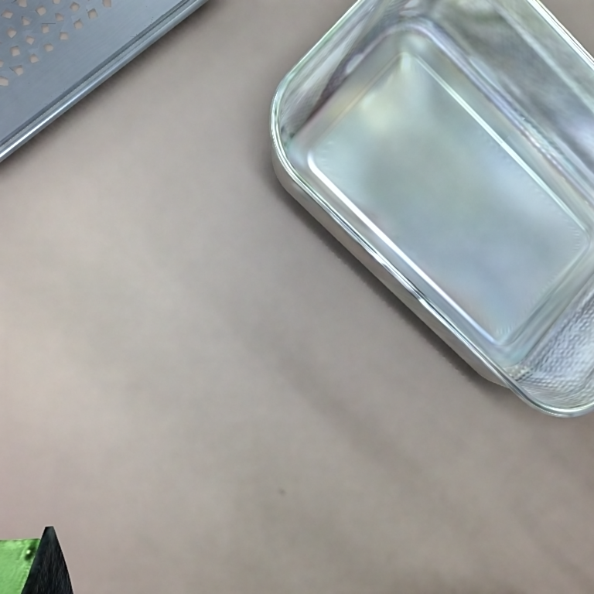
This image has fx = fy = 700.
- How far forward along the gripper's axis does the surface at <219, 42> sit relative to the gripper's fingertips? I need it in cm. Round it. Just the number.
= 26
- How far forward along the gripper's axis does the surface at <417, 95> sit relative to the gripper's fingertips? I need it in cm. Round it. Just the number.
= 27
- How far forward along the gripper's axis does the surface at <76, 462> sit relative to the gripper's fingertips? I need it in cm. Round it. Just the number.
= 15
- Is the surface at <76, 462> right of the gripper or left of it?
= left
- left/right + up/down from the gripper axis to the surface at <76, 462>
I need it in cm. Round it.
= left 10, down 13
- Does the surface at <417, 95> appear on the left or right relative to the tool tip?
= right
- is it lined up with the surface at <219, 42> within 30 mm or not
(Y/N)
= N
